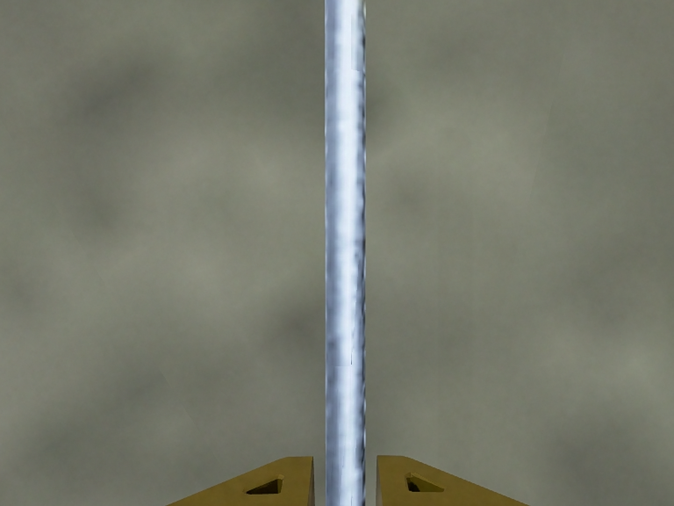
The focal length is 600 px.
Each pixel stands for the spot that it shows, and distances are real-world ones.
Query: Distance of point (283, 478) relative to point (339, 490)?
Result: ~0.5 in
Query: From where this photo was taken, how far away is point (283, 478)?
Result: ~3.2 in
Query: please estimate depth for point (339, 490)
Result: ~3.6 in
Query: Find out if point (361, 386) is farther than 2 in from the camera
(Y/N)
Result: Y
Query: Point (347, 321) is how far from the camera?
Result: ~3.5 in
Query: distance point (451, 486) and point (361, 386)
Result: ~0.8 in
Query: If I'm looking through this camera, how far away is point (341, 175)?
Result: ~3.5 in
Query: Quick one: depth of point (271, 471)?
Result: ~3.3 in
